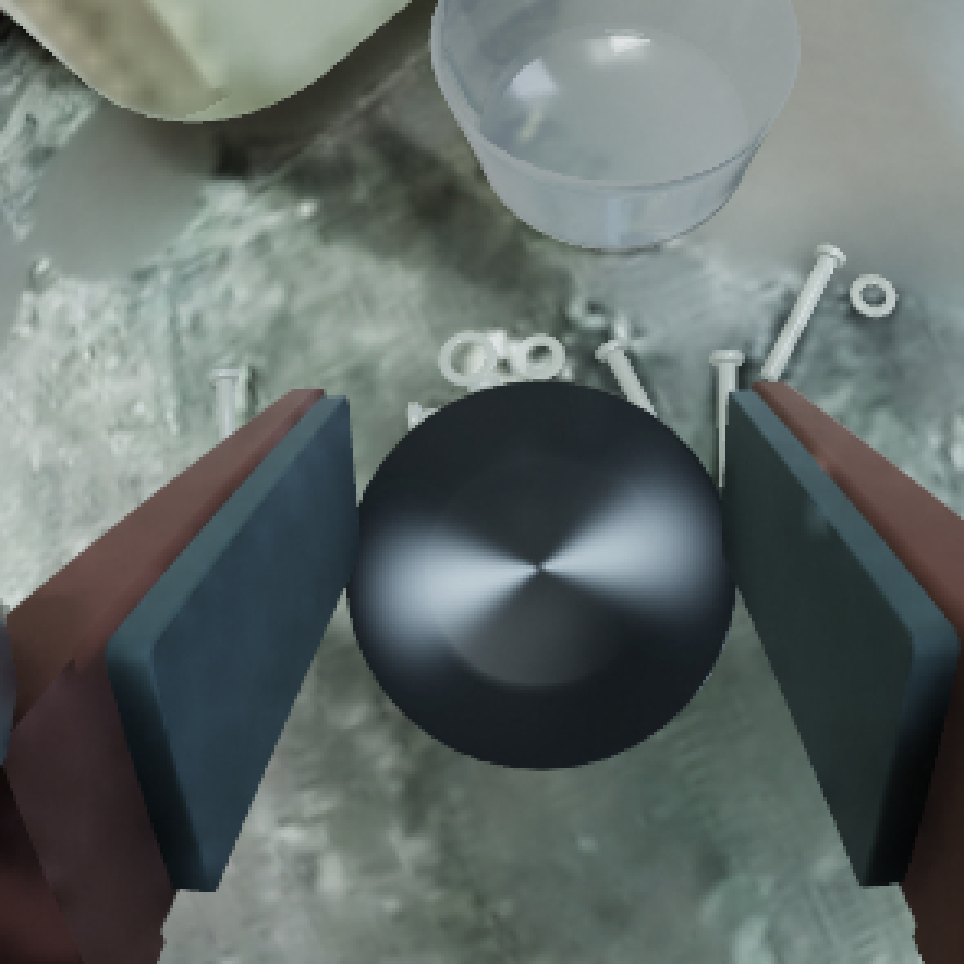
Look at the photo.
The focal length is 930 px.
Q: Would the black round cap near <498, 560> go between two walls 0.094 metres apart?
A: yep
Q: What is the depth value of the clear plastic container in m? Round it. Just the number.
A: 0.19
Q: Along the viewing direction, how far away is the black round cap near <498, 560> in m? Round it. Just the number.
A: 0.11
